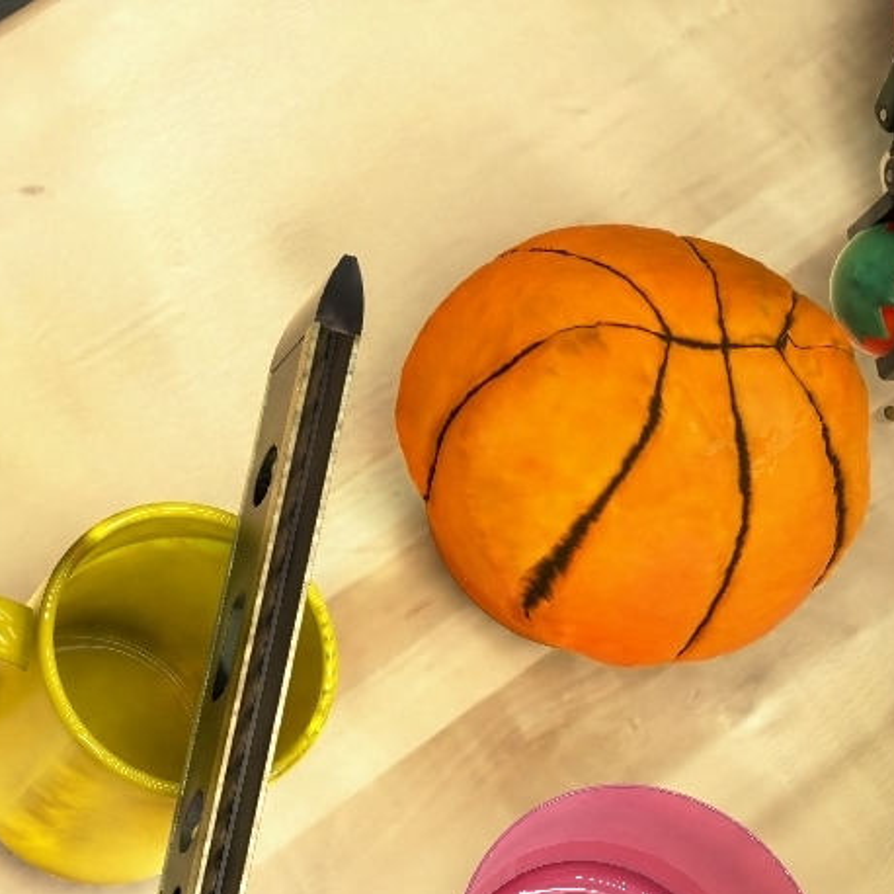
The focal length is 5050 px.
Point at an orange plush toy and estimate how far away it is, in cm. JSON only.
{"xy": [705, 514], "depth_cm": 144.2}
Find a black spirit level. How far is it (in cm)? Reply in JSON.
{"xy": [305, 475], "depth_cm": 138.4}
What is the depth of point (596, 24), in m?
1.629
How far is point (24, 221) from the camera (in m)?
1.539
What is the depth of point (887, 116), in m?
1.557
